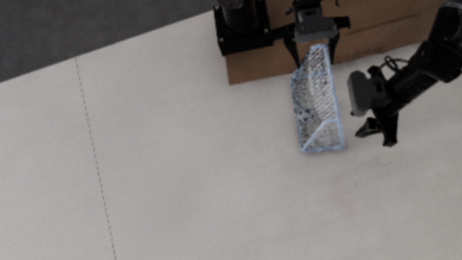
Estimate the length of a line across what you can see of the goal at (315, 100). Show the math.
Real span ≈ 21.0 cm
Edges: (308, 51), (323, 150)
Apparent span = √((323 - 308)² + (150 - 51)²) = 100 px
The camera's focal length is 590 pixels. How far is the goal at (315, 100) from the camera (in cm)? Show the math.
Distance from the camera = focal length · real span / apparent span = 590 · 21.0 / 100 = 123.9 cm
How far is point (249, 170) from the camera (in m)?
1.25
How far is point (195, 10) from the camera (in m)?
2.43
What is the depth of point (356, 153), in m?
1.24
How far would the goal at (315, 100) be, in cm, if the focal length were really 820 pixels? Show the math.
Distance from the camera = focal length · real span / apparent span = 820 · 21.0 / 100 = 172.2 cm
